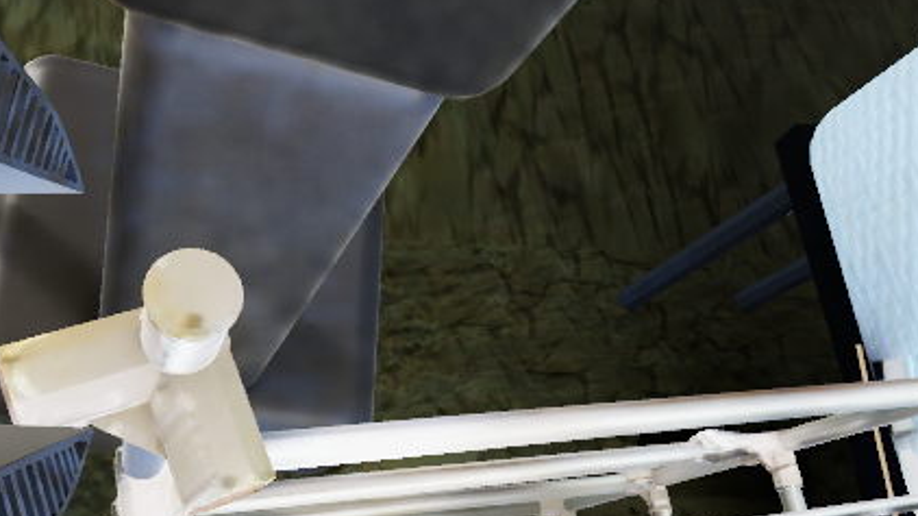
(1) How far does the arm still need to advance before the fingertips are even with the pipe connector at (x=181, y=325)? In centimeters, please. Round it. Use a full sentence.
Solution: To be level with the pipe connector, the gripper must still advance 2 centimetres.
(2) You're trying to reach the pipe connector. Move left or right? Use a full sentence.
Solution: In the photo, the pipe connector is found to the right of the gripper.
